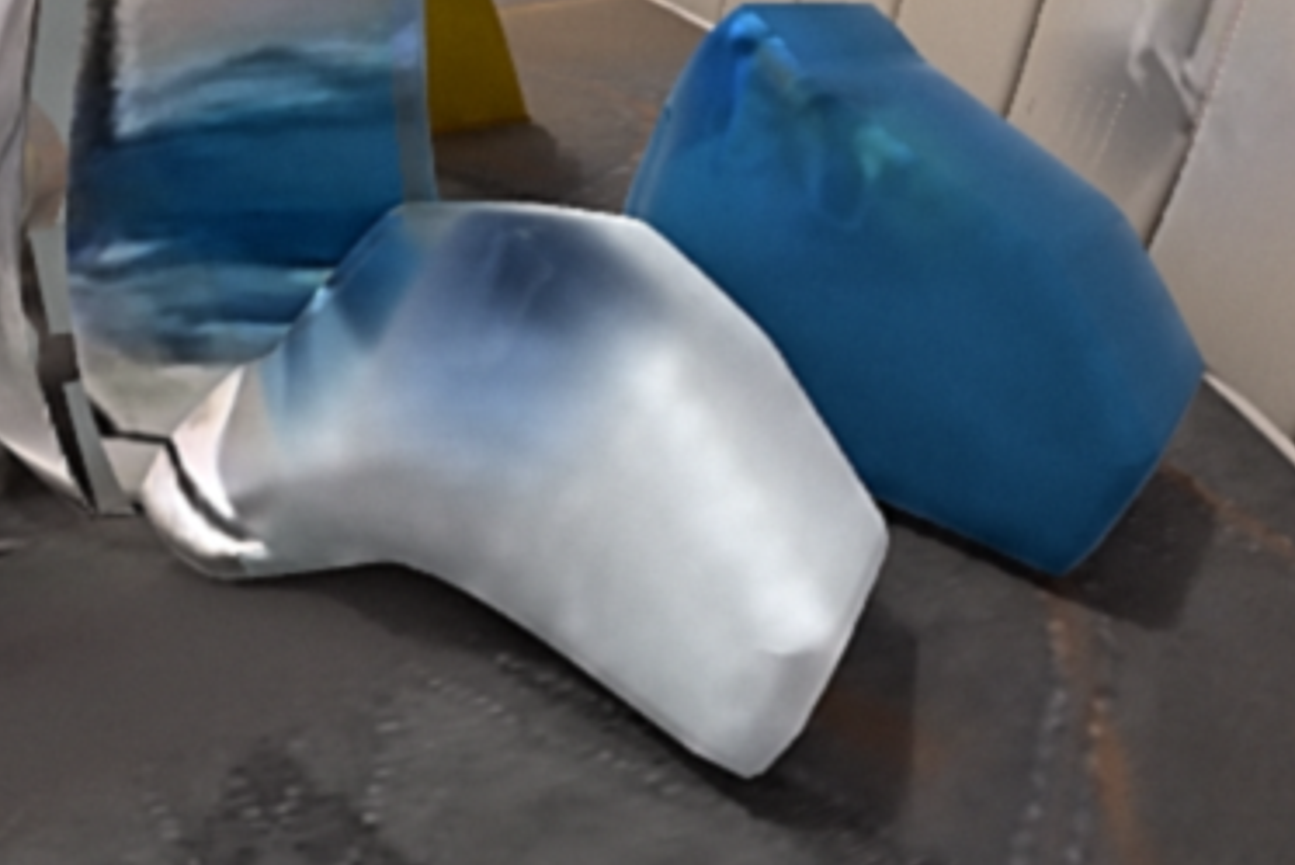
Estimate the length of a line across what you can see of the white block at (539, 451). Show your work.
True span ≈ 12.1 cm
Edges: (483, 600), (627, 218)
Apparent span = √((627 − 483)² + (600 − 218)²) = 408 px
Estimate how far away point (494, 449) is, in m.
0.208
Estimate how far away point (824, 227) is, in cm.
25.7
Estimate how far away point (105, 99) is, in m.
0.191
